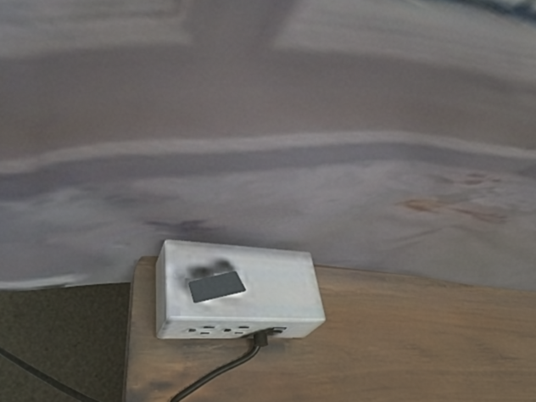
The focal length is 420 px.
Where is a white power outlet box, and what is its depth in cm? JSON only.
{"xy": [229, 287], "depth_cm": 34.1}
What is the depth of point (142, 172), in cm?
27.7
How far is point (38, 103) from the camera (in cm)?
21.1
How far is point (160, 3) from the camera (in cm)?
18.6
